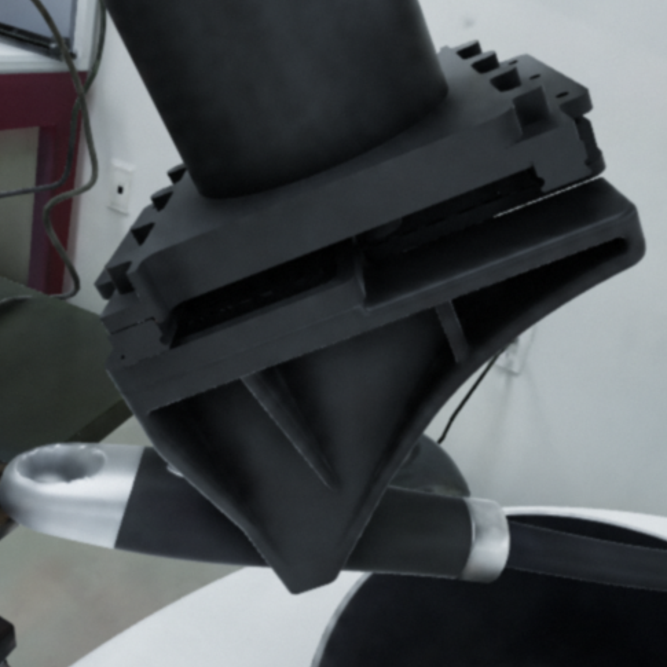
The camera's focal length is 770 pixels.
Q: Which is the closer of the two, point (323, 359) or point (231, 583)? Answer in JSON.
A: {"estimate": "point (323, 359)"}
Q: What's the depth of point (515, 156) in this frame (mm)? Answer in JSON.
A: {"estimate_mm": 126}
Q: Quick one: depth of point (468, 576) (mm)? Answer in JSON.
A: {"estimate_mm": 205}
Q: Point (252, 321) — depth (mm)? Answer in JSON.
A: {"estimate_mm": 137}
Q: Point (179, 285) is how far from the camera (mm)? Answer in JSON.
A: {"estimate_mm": 137}
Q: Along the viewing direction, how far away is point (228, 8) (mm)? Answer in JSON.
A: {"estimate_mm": 123}
